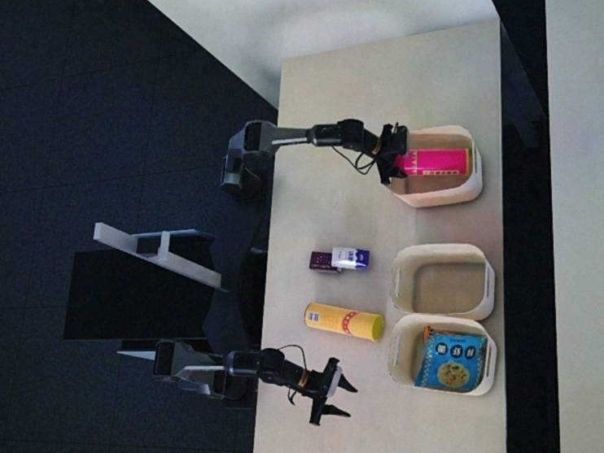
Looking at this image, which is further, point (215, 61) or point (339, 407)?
point (215, 61)

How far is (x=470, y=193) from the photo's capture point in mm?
2128

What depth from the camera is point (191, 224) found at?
3.514m

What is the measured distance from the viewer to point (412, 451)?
2052 millimetres

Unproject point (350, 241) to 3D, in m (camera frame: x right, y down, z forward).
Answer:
(0.138, 0.044, 2.303)

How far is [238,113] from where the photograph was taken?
3.579 m

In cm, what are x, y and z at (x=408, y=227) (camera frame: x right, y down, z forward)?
(29.3, 0.2, 223.7)

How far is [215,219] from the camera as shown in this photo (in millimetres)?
3468

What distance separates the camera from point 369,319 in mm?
2137

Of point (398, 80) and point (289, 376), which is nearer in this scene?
point (289, 376)

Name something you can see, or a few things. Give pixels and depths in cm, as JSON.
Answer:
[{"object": "white bin", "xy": [433, 270], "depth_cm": 216.4}, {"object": "dark purple drink carton", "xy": [319, 265], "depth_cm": 228.7}, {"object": "orange yellow chip can", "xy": [356, 327], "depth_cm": 214.5}, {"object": "blue instant noodle bag", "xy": [466, 362], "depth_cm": 196.2}]

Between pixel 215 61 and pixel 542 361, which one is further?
pixel 215 61

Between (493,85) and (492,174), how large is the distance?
0.860ft

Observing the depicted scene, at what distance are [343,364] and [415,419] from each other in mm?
248

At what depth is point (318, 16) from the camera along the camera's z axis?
2340 mm

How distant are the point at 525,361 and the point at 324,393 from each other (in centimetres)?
115.6

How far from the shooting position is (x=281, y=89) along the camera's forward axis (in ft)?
8.429

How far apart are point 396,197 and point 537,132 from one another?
36.50 inches
